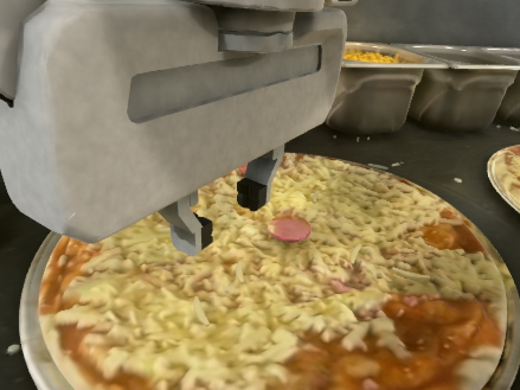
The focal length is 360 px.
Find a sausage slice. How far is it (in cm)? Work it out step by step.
Pixel: (295, 234)
Edge pixels: (267, 228), (311, 228)
Size in pixels = 311 - 267 = 44 px
Real size ≈ 3.4 cm
Distance = focal length × real size / size in pixels = 360 × 3.4 / 44 = 27.8 cm
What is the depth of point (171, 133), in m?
0.138
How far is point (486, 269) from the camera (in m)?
0.271
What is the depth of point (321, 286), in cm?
24.5
